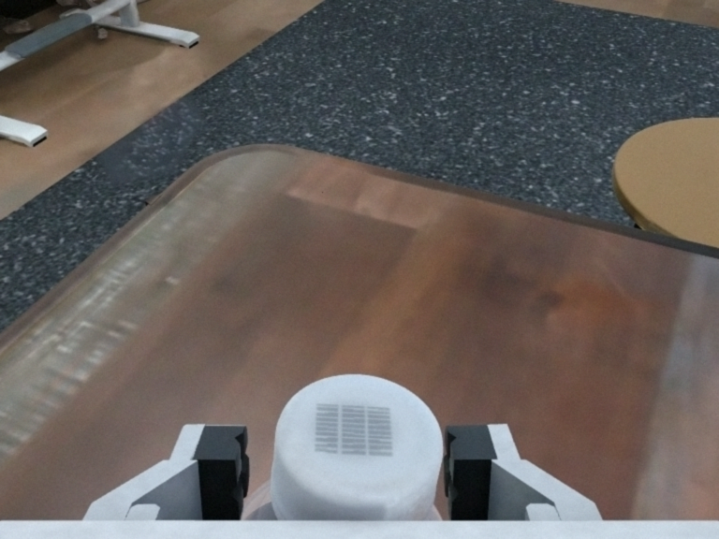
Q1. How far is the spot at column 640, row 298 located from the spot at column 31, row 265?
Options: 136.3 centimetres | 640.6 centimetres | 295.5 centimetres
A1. 136.3 centimetres

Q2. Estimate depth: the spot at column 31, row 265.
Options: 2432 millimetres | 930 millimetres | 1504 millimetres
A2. 1504 millimetres

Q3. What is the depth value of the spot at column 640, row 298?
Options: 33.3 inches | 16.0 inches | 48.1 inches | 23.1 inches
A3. 16.0 inches

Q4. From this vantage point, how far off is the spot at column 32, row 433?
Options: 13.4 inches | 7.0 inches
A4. 13.4 inches

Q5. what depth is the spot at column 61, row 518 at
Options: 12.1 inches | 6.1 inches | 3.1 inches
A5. 12.1 inches

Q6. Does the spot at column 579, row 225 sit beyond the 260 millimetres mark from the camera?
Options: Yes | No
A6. Yes

